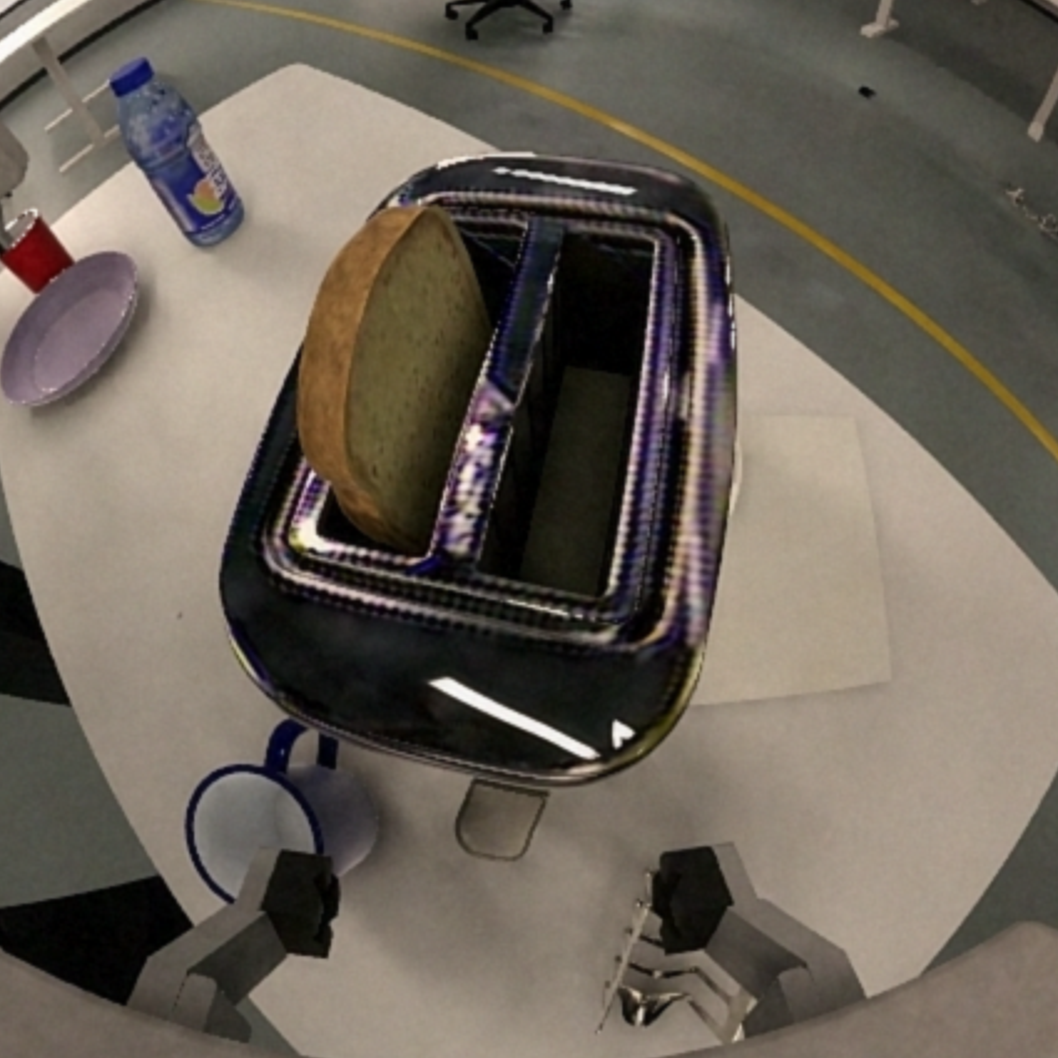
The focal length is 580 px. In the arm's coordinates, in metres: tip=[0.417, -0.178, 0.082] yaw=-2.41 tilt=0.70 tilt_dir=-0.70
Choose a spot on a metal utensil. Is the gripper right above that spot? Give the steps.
Metal utensil: pixel (641, 1006)
Going straight down, the gripper lands at: (520, 813)
Error right in the image ≈ 0.060 m
Error up in the image ≈ -0.148 m
Image right, in the arm's axes = (cos(yaw), sin(yaw)) = (cos(-2.41), sin(-2.41)) = (-0.744, -0.668)
Image up, in the arm's axes = (-sin(yaw), cos(yaw)) = (0.668, -0.744)
Move = error right × image right + error up × image up = 0.060 × (-0.744, -0.668) + (-0.148) × (0.668, -0.744) = (-0.144, 0.070) m
Target = tip + move = (0.417, -0.178) + (-0.144, 0.070) = (0.273, -0.108) m
Length of the move = √((-0.144)² + 0.070²) = 0.160 m
Lined up (within 0.02 m)? 0.160 ≥ 0.02, so no
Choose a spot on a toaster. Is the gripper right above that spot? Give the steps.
Toaster: pixel (372, 646)
Going straight down, the gripper lands at: (520, 813)
Error right in the image ≈ -0.039 m
Error up in the image ≈ 0.054 m
Image right, in the arm's axes = (cos(yaw), sin(yaw)) = (cos(-2.41), sin(-2.41)) = (-0.744, -0.668)
Image up, in the arm's axes = (-sin(yaw), cos(yaw)) = (0.668, -0.744)
Move = error right × image right + error up × image up = -0.039 × (-0.744, -0.668) + 0.054 × (0.668, -0.744) = (0.065, -0.014) m
Target = tip + move = (0.417, -0.178) + (0.065, -0.014) = (0.482, -0.192) m
Length of the move = √(0.065² + (-0.014)²) = 0.066 m
Lined up (within 0.02 m)? 0.066 ≥ 0.02, so no
